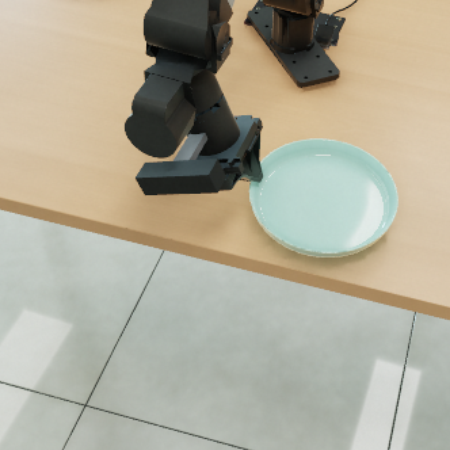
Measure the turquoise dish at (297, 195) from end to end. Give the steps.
True span ~ 18.3 cm
Endpoints: (249, 197), (398, 197)
Span in pixels = 398 - 249 = 149 px
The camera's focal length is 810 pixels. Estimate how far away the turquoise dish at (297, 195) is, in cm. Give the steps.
Depth = focal length * true span / span in pixels = 810 * 18.3 / 149 = 99.5 cm
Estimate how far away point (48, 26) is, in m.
1.249
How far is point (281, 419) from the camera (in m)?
1.604
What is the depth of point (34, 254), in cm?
185.0
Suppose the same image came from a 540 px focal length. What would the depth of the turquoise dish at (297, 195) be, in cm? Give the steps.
Depth = focal length * true span / span in pixels = 540 * 18.3 / 149 = 66.3 cm
